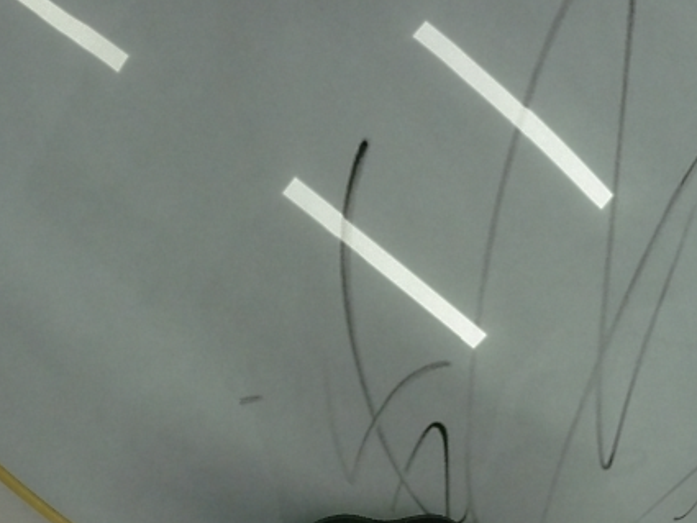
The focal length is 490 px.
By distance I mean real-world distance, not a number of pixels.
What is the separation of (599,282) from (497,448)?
4.1 centimetres

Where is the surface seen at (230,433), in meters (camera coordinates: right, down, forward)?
(-0.025, 0.036, 0.096)

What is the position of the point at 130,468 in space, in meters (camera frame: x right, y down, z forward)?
(-0.051, 0.048, 0.100)

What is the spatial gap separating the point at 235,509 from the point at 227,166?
3.02 inches

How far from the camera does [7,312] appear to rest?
9.1 centimetres

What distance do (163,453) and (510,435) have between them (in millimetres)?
76

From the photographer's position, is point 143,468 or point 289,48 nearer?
point 289,48

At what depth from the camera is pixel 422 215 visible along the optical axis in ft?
0.275

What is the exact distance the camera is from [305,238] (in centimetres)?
8.5

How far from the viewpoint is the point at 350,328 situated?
0.293ft

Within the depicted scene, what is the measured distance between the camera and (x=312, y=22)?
7.5 cm

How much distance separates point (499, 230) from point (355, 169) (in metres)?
0.027

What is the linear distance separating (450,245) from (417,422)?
1.45 inches

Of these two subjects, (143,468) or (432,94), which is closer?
(432,94)

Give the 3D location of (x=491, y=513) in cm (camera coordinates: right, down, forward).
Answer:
(3.4, 5.9, 10.1)

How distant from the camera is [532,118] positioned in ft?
0.258

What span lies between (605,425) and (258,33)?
10.5cm

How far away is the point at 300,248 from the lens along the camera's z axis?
8.6 cm

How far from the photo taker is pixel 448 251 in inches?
3.36

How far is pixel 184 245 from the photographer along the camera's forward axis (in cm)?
8.6
